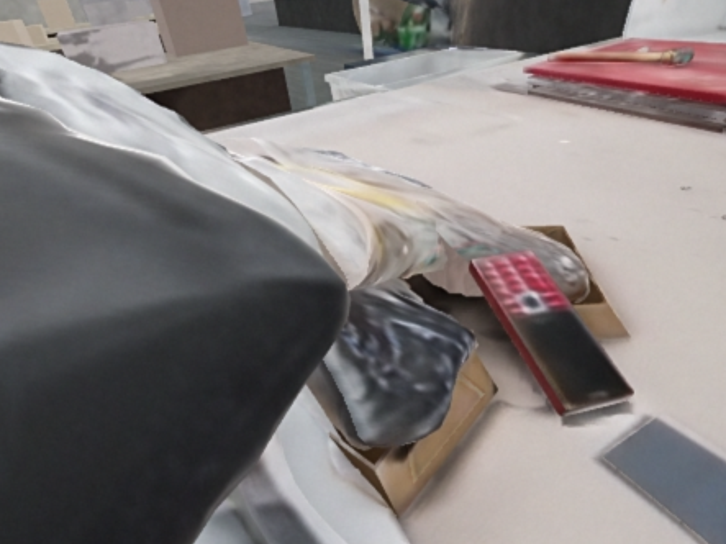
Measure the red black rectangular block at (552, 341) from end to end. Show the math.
Physical span ≈ 13.8 cm
Edges: (491, 255), (599, 407)
Span in the image = √((599 - 491)² + (407 - 255)²) = 186 px
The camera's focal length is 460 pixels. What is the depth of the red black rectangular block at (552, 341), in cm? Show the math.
Depth = focal length · physical span / span in the image = 460 · 13.8 / 186 = 34.1 cm
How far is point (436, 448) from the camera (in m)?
0.30
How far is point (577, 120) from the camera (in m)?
0.85
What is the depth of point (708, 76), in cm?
85.2
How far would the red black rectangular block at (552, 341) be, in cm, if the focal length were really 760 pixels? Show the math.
Depth = focal length · physical span / span in the image = 760 · 13.8 / 186 = 56.4 cm
